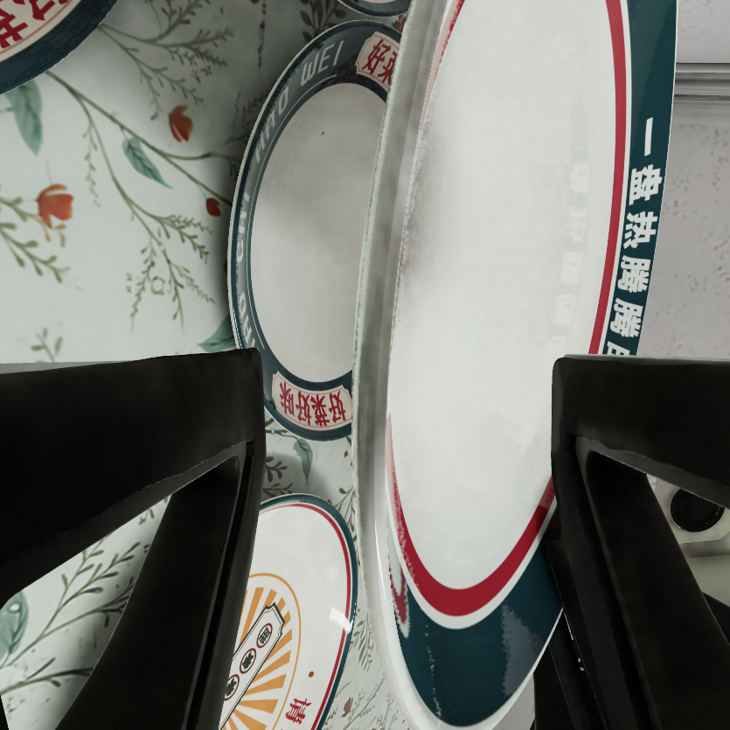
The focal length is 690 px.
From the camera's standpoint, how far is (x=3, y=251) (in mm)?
185

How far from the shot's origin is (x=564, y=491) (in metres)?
0.08

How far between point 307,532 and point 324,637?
7.4 centimetres

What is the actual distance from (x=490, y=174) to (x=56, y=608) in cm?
19.6

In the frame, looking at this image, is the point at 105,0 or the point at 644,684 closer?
the point at 644,684

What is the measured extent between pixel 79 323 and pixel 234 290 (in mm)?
51

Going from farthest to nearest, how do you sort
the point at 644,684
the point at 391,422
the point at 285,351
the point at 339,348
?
the point at 339,348
the point at 285,351
the point at 391,422
the point at 644,684

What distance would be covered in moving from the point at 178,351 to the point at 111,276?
1.60 inches

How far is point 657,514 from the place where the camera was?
0.07 meters

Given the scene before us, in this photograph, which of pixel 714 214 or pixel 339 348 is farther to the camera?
pixel 714 214

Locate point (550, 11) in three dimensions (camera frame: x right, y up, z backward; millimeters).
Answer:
(36, 68, -132)

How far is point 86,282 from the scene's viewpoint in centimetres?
20.9

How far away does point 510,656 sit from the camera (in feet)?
0.50

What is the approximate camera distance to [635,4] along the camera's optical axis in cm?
16.5

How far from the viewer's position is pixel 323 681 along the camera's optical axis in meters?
0.37

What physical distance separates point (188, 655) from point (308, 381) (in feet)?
0.80

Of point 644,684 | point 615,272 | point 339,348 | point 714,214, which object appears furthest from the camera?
point 714,214

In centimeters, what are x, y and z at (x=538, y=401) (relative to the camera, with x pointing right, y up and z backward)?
(4.5, -0.9, -17.7)

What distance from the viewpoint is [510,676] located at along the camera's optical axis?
0.486ft

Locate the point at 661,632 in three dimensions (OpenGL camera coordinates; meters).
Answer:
(0.027, -0.025, -0.064)

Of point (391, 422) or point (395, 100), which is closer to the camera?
point (395, 100)

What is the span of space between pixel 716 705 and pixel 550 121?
0.383ft

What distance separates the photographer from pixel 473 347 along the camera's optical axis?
0.418ft
